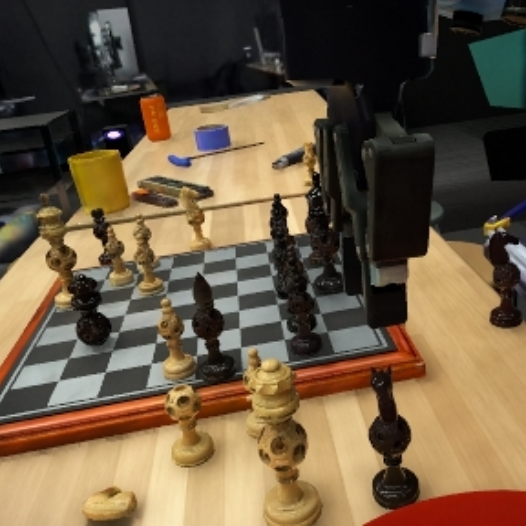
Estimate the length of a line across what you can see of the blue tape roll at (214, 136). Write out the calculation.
Physical size ≈ 8.6 cm
Edges: (195, 140), (229, 133)
Size in pixels = sqrt((229 - 195)^2 + (140 - 133)^2) = 35 px
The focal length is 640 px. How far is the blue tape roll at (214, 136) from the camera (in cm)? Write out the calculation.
Distance = focal length * physical size / size in pixels = 640 * 8.6 / 35 = 157.3 cm
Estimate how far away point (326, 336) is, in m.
0.568
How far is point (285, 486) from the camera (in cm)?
38.7
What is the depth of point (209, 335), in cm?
50.5
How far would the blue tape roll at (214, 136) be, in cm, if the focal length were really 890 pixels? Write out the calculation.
Distance = focal length * physical size / size in pixels = 890 * 8.6 / 35 = 218.7 cm
